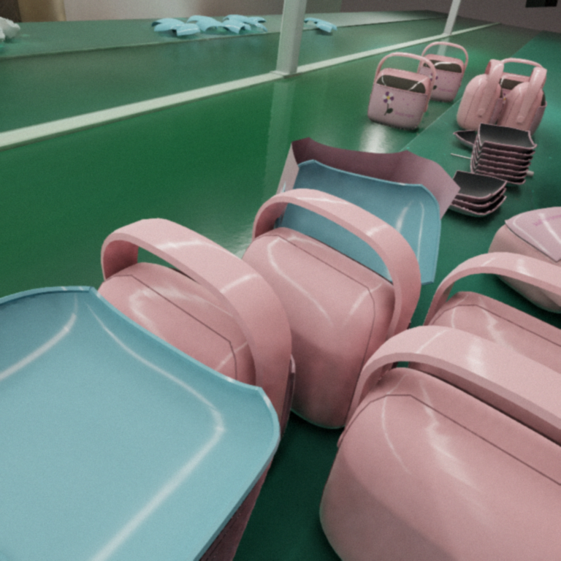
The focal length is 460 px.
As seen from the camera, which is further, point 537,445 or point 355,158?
point 355,158

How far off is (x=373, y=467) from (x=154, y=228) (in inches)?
5.27

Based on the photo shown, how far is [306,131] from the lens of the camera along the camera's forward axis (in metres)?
0.788

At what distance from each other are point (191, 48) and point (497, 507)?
1392 millimetres

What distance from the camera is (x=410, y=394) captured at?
0.180 metres

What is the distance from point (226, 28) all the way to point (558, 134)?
1115 millimetres

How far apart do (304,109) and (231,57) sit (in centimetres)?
48.8

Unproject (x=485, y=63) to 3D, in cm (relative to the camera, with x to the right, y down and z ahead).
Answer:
(82.8, -87.8, 185.6)

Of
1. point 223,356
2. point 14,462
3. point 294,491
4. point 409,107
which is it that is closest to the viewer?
point 14,462

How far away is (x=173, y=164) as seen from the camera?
597 millimetres

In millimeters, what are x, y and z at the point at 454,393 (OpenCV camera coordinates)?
(71, 46, 186)

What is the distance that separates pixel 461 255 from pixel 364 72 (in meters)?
1.025

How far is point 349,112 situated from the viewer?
3.053 ft

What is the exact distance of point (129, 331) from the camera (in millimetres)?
160

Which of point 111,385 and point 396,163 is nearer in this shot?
point 111,385

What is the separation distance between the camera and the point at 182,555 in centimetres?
10.5

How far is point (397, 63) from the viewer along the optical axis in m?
1.546

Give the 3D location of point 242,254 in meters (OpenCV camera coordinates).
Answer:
(-0.037, -0.025, 0.439)

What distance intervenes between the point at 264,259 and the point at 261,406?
0.437ft

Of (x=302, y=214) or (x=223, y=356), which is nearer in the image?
(x=223, y=356)

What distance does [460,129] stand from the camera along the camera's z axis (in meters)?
0.909

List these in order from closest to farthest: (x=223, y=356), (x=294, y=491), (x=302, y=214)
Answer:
1. (x=223, y=356)
2. (x=294, y=491)
3. (x=302, y=214)

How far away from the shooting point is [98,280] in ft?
1.241
